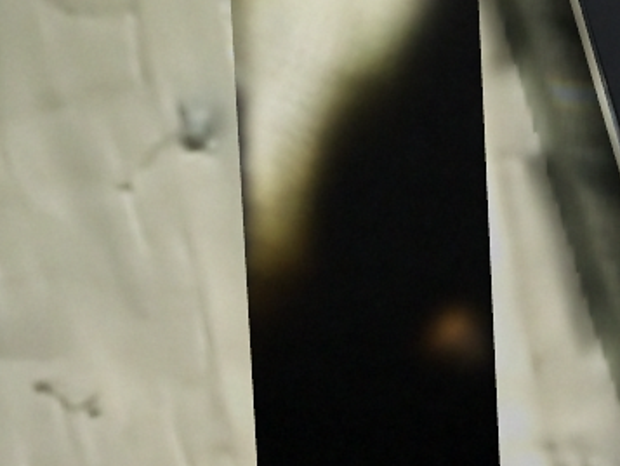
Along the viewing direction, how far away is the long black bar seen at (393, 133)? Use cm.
9 centimetres
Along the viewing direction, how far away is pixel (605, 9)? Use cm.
19 centimetres
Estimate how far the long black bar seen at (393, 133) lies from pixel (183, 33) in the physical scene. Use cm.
13 centimetres
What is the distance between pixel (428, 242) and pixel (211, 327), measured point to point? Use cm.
14 centimetres
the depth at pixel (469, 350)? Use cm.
9 centimetres
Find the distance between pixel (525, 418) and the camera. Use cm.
22 centimetres
